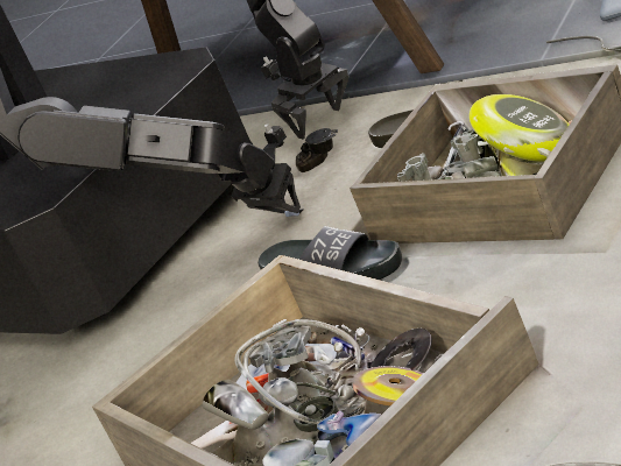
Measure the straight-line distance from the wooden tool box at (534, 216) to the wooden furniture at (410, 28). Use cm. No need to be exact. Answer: The direct distance between the wooden tool box at (534, 216) and the wooden furniture at (410, 28) works out to 75 cm.
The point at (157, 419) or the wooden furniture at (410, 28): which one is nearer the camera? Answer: In this photo, of the point at (157, 419) and the wooden furniture at (410, 28), the one closer to the camera is the point at (157, 419).
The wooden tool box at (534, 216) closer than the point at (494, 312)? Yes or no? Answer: No.
